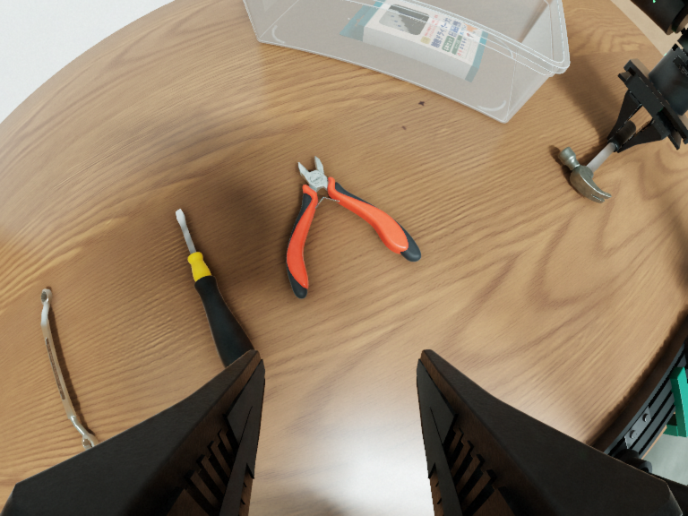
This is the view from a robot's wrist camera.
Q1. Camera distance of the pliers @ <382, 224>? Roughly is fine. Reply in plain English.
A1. The camera is 0.23m from the pliers @ <382, 224>.

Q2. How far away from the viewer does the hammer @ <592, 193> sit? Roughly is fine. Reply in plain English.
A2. The camera is 0.24m from the hammer @ <592, 193>.

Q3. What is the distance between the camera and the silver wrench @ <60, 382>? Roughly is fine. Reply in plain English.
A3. 0.19m from the camera.

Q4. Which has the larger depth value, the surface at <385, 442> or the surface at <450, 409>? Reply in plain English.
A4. The surface at <385, 442> is further away.

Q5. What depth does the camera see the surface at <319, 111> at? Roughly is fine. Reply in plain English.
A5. Estimated at 0.27m.

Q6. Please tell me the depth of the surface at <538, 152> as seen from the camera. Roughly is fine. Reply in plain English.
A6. 0.27m, roughly.

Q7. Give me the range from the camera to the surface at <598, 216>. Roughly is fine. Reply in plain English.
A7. 0.25m from the camera.

